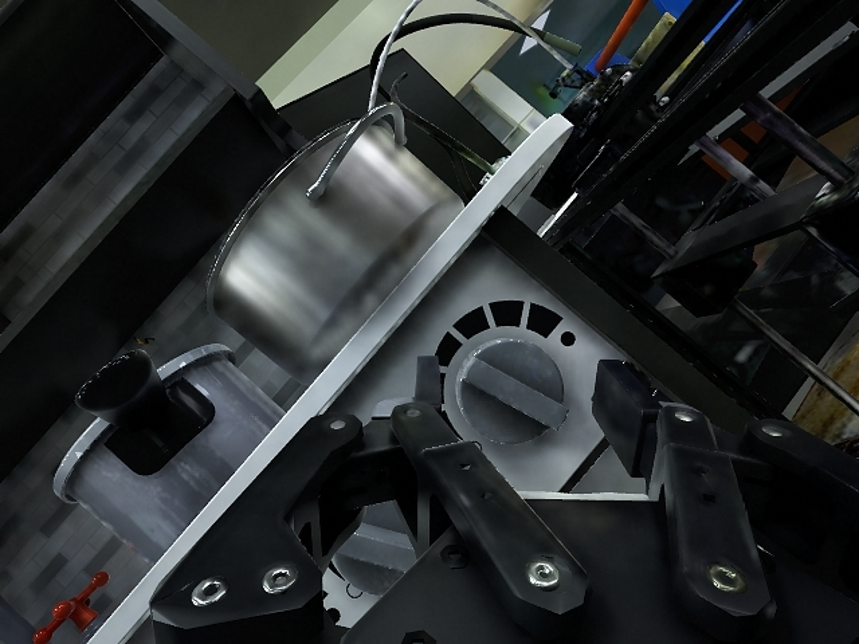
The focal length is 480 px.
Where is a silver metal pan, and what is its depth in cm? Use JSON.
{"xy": [299, 275], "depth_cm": 17.0}
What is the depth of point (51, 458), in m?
0.45
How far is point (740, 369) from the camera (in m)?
0.93
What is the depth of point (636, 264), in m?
0.77
